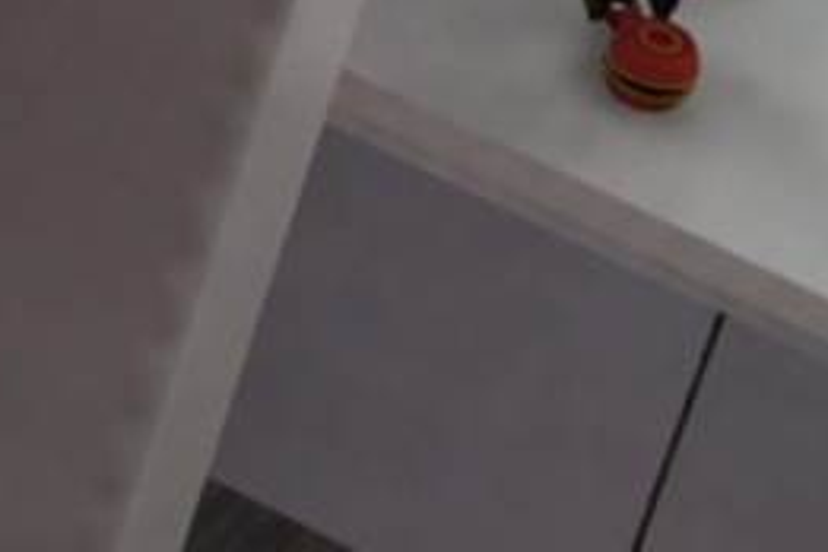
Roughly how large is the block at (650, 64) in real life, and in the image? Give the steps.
Actual size ≈ 5.1 cm
Opposite edges: (612, 37), (691, 92)
Apparent size = √((691 - 612)² + (92 - 37)²) = 96 px
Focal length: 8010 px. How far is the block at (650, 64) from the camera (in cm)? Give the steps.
Depth = focal length × actual size / apparent size = 8010 × 5.1 / 96 = 425.5 cm
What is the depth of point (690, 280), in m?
4.12
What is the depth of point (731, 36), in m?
4.22
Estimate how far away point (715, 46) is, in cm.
421.0
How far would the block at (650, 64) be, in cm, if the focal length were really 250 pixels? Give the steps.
Depth = focal length × actual size / apparent size = 250 × 5.1 / 96 = 13.3 cm
